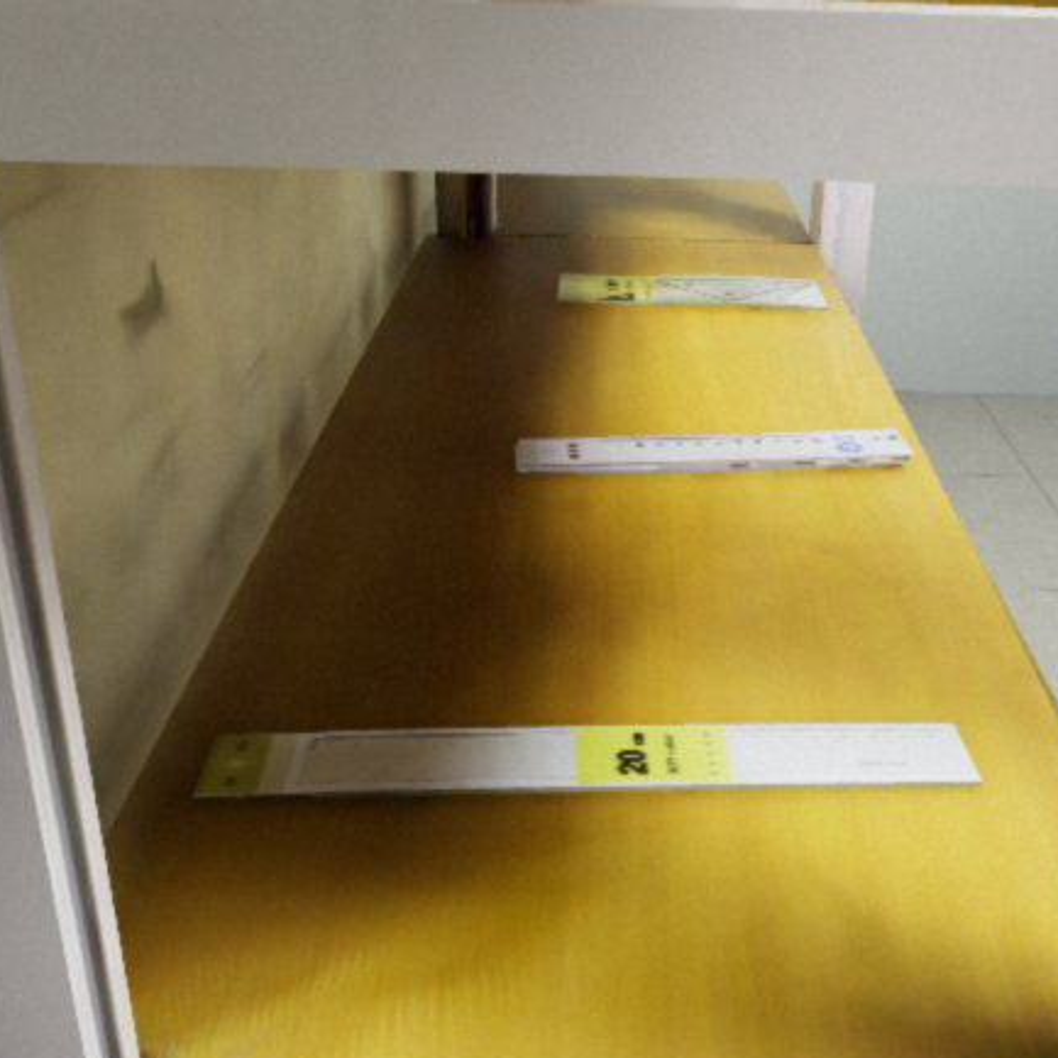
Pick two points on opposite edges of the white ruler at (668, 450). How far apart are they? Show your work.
Physical span ~ 19.4 cm
Endpoints: (520, 454), (905, 444)
Span in the image = sqrt((905 - 520)**2 + (454 - 444)**2) = 385 px
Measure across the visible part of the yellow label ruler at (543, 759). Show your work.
Physical span ~ 24.7 cm
Endpoints: (205, 765), (967, 753)
Span in the image = sqrt((967 - 205)**2 + (765 - 753)**2) = 762 px
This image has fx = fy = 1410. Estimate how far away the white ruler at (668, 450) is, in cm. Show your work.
Distance from the camera = focal length * physical span / span in the image = 1410 * 19.4 / 385 = 71.0 cm
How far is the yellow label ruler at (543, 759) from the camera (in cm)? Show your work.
Distance from the camera = focal length * physical span / span in the image = 1410 * 24.7 / 762 = 45.7 cm
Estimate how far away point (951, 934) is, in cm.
38.9
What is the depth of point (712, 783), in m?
0.45
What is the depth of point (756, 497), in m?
0.67
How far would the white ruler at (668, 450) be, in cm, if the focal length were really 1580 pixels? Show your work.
Distance from the camera = focal length * physical span / span in the image = 1580 * 19.4 / 385 = 79.6 cm
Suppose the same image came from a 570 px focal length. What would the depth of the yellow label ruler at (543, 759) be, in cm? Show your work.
Distance from the camera = focal length * physical span / span in the image = 570 * 24.7 / 762 = 18.5 cm
